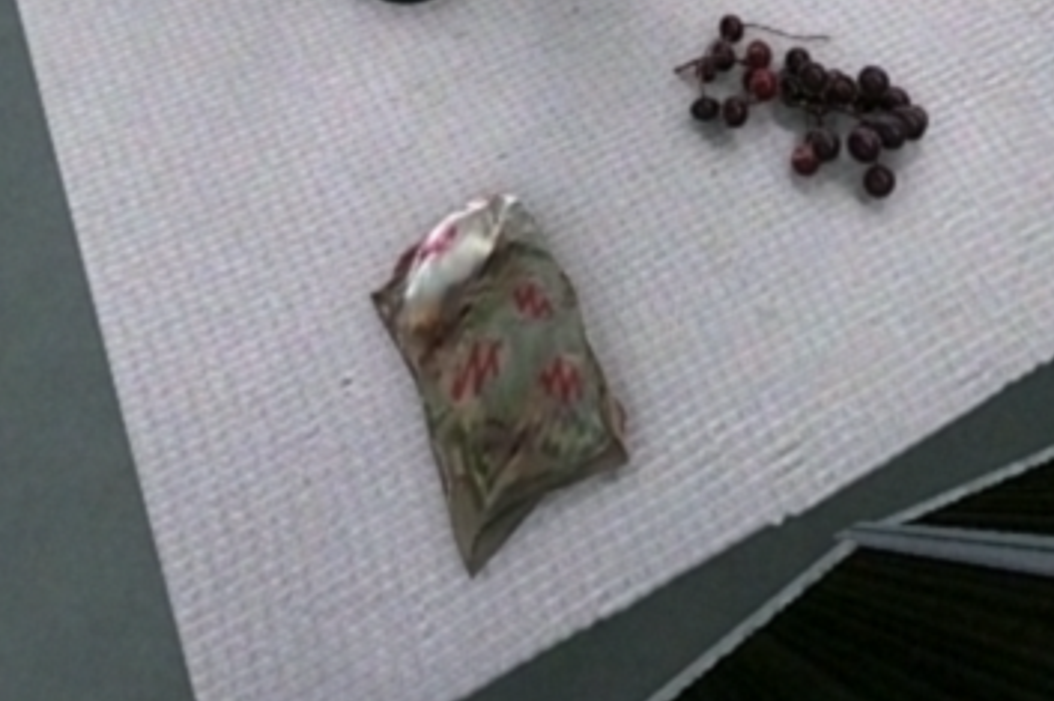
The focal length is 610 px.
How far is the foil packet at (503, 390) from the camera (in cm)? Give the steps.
Physical span ≈ 16.0 cm
Endpoints: (436, 229), (547, 494)
Span in pixels = √((547 − 436)² + (494 − 229)²) = 287 px
Distance from the camera = focal length × physical span ÷ span in pixels = 610 × 16.0 ÷ 287 = 34.0 cm
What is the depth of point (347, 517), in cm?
33.1
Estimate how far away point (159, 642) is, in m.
0.922
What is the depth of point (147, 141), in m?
0.413
